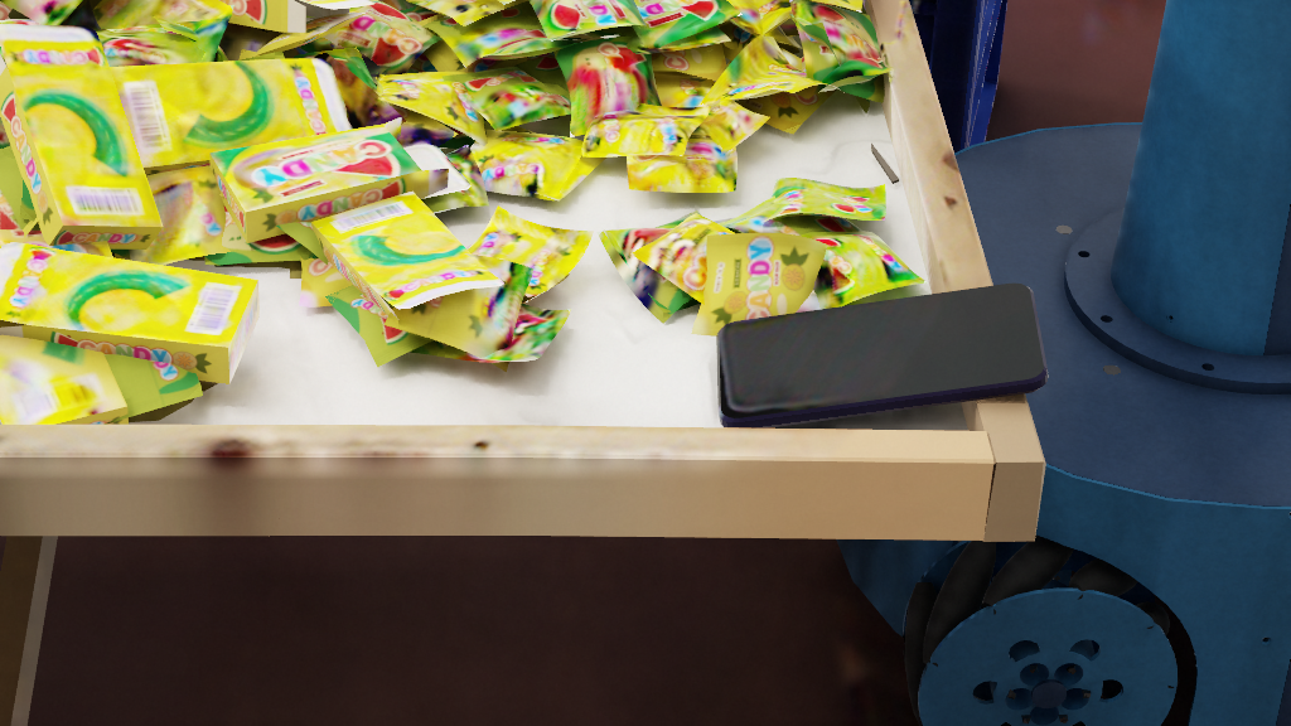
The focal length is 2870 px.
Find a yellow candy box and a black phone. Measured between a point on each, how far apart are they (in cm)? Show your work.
Yellow candy box: pixel (419, 269), depth ≈ 135.4 cm
Black phone: pixel (908, 345), depth ≈ 133.7 cm
Difference across the image ≈ 23.2 cm
Depth difference = 135.4 - 133.7 = 1.7 cm
Distance = sqrt(difference across the image^2 + depth difference^2) = sqrt(23.2^2 + 1.7^2) = 23.3 cm
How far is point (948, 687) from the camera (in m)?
2.007
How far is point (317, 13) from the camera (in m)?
1.562
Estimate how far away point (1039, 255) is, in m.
2.177
